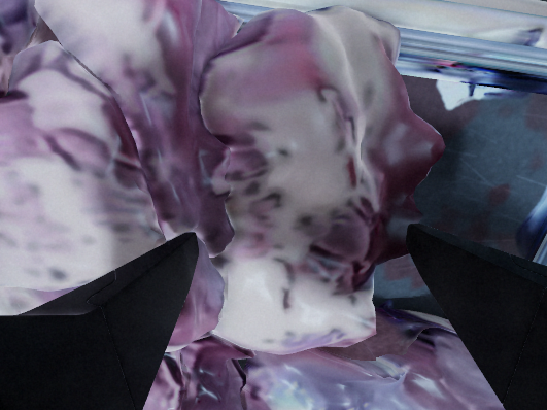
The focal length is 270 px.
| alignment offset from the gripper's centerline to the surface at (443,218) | 136 mm to the right, 47 mm down |
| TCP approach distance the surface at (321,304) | 23 mm |
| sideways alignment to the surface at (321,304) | 15 mm to the right |
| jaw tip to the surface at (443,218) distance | 182 mm |
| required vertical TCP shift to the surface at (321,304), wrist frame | 55 mm down |
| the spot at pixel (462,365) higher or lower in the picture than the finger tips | lower |
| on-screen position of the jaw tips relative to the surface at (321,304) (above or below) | above |
